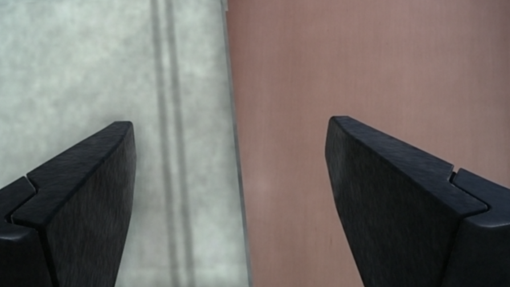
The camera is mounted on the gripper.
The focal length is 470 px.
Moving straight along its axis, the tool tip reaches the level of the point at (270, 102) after 0.103 m.
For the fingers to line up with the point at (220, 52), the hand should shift 0.001 m left.
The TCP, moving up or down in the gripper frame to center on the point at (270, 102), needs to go 0.035 m down.
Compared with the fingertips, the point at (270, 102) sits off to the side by 0.024 m right.
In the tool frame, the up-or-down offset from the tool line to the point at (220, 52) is 0.014 m up.
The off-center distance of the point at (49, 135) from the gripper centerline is 0.045 m left.
